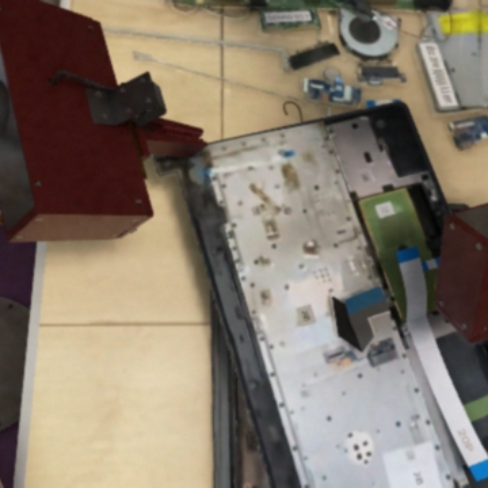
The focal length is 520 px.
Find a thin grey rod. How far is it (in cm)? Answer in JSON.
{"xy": [141, 58], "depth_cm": 54.2}
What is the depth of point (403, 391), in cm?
43.5
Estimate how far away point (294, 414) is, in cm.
41.7
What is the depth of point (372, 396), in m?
0.430
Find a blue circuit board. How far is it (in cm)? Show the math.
Location: (336, 87)
Opposite edges: (302, 80), (360, 89)
Size in pixels = sqrt((360 - 302)**2 + (89 - 80)**2) = 59 px
Actual size ~ 6.5 cm
Depth = focal length * actual size / size in pixels = 520 * 6.5 / 59 = 57.3 cm
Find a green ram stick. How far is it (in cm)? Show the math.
Location: (296, 22)
Opposite edges: (260, 21), (318, 17)
Size in pixels = sqrt((318 - 260)**2 + (21 - 17)**2) = 58 px
Actual size ~ 6.7 cm
Depth = focal length * actual size / size in pixels = 520 * 6.7 / 58 = 60.1 cm
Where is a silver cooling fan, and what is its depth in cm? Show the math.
Location: (384, 45)
Opposite edges: (337, 33), (399, 38)
Size in pixels = sqrt((399 - 337)**2 + (38 - 33)**2) = 62 px
Actual size ~ 7.2 cm
Depth = focal length * actual size / size in pixels = 520 * 7.2 / 62 = 60.4 cm
